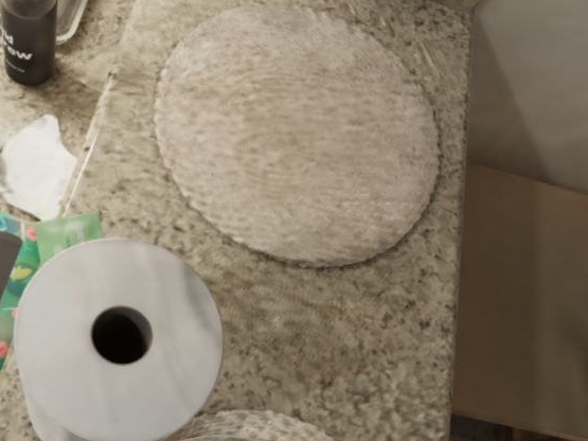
The woven placemat at <336, 103> measures 39.0 cm across.
The black bottle at <28, 25> appears at a camera distance of 86.9 cm.
The woven placemat at <336, 103> has a depth from the camera of 95.1 cm.
